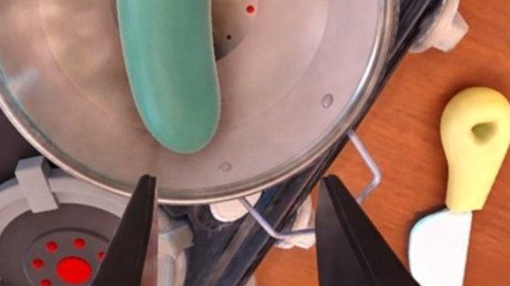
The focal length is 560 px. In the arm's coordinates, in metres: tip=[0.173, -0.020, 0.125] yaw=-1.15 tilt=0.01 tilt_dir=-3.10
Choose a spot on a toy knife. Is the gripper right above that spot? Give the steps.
Toy knife: at (480, 135)
Going straight down, the gripper lands at: (220, 62)
Gap right in the picture ~ 0.105 m
Gap up in the picture ~ -0.046 m
Picture right, in the arm's axes = (cos(yaw), sin(yaw)) = (cos(-1.15), sin(-1.15)) = (0.408, -0.913)
Picture up, in the arm's axes = (-sin(yaw), cos(yaw)) = (0.913, 0.408)
Move = gap right * picture right + gap up * picture up = 0.105 * (0.408, -0.913) + (-0.046) * (0.913, 0.408) = (0.001, -0.115) m
Goal = tip + move = (0.173, -0.020) + (0.001, -0.115) = (0.174, -0.135) m
Distance to move = sqrt(0.001**2 + (-0.115)**2) = 0.115 m
Lined up (within 0.02 m)? 0.115 >= 0.02, so no
